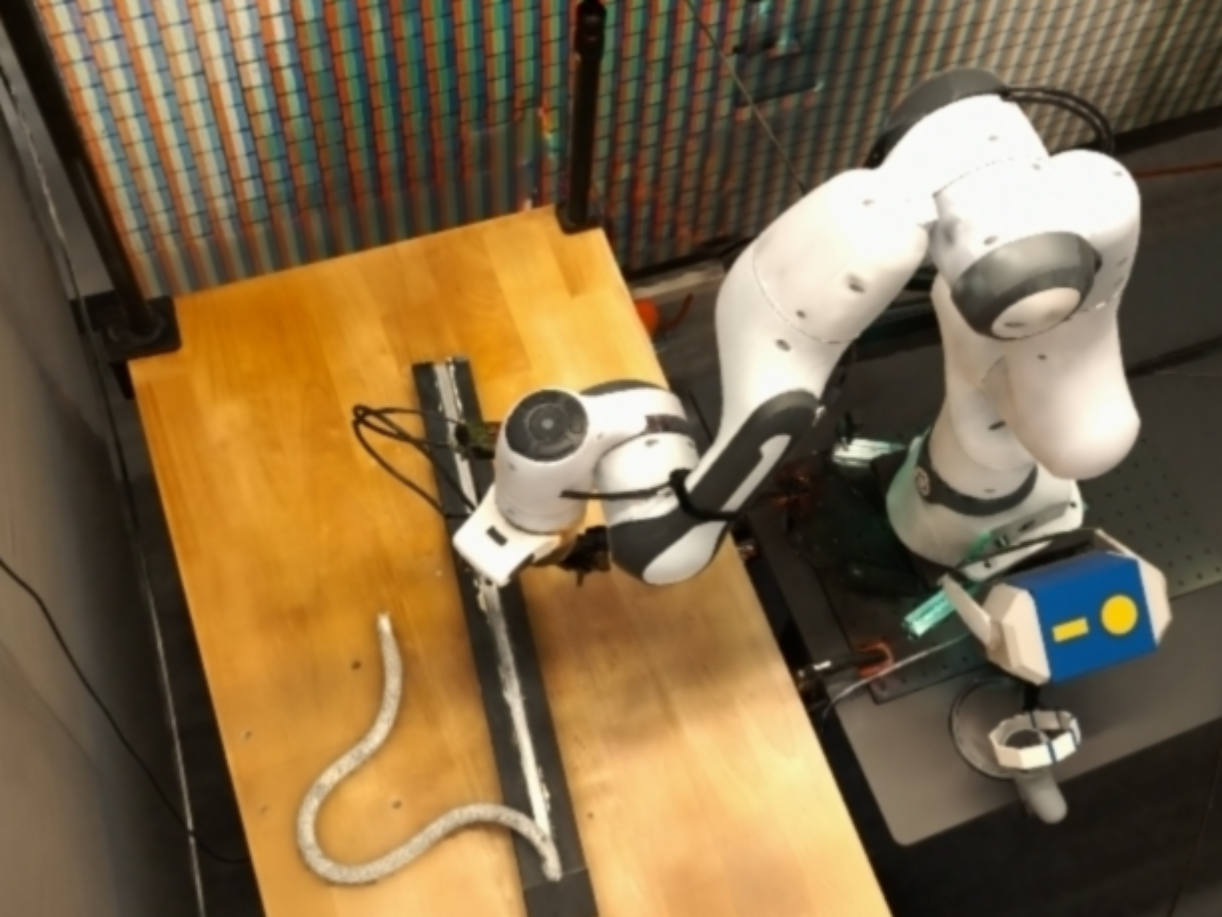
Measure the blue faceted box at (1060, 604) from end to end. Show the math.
Actual size ≈ 19.6 cm
Endpoints: (972, 632), (1159, 573)
Apparent size = √((1159 - 972)² + (632 - 573)²) = 196 px
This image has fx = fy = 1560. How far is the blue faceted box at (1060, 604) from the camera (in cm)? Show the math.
Depth = focal length × actual size / apparent size = 1560 × 19.6 / 196 = 156.0 cm
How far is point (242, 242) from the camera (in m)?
2.229
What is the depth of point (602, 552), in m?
1.539
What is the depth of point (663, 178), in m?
2.483
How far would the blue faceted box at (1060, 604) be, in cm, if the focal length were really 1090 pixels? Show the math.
Depth = focal length × actual size / apparent size = 1090 × 19.6 / 196 = 109.0 cm
